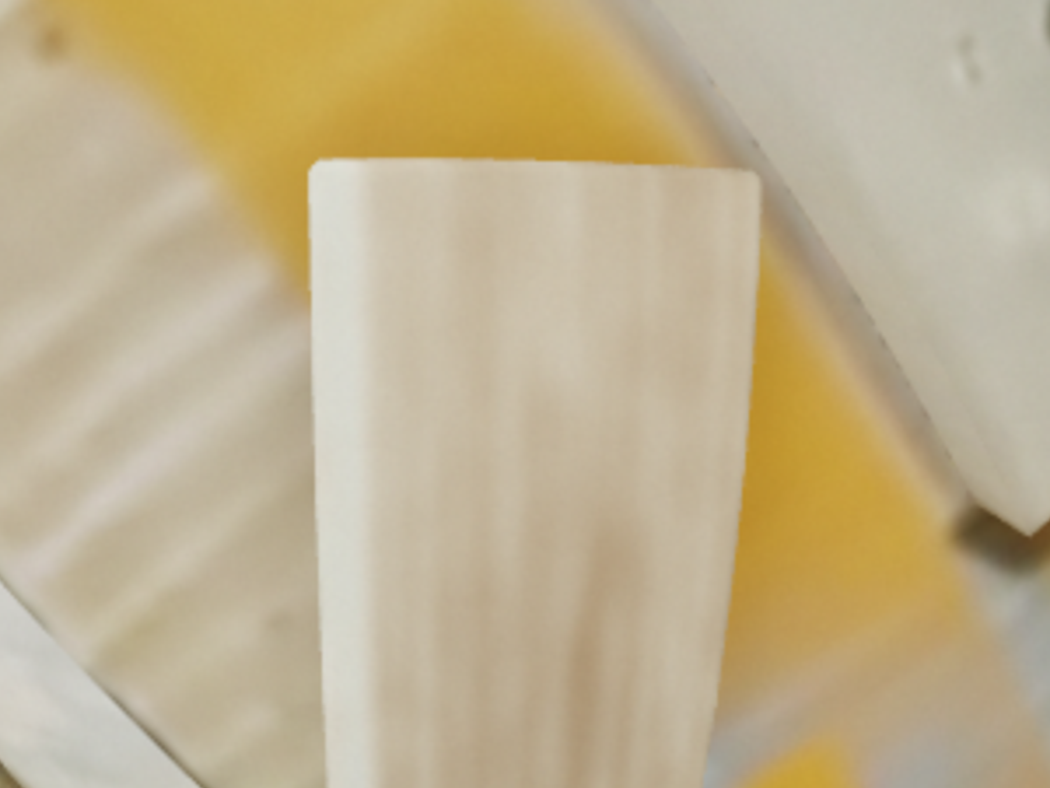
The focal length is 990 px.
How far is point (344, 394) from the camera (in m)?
0.10
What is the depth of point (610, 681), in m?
0.11
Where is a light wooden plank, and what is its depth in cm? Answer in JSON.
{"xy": [558, 418], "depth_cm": 10.4}
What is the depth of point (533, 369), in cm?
10.3
